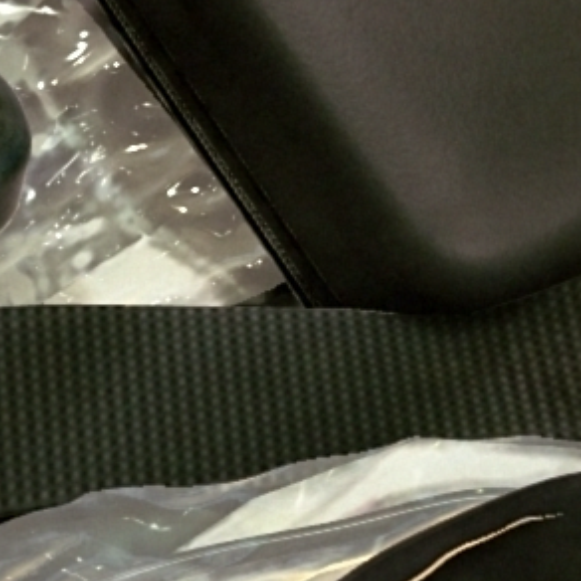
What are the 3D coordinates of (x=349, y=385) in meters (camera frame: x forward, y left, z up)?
(0.385, -0.007, -0.012)

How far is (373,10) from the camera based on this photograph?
401 millimetres

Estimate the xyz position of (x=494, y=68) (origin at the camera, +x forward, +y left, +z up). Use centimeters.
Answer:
(40.1, -2.6, 2.9)

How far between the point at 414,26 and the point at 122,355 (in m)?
0.058

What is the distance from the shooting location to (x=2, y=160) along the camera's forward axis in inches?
16.54

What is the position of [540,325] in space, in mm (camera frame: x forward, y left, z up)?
(392, -32, -4)

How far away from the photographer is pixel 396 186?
39.5 cm

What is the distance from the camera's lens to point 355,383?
15.16 inches

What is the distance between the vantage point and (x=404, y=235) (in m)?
0.393

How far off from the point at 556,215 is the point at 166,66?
0.190 feet

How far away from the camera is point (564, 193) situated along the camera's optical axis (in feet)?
1.304

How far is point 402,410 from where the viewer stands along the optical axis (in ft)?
1.248

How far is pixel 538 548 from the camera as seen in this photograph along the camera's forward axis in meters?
0.331

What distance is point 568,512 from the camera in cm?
33.1

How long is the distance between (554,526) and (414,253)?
70 millimetres
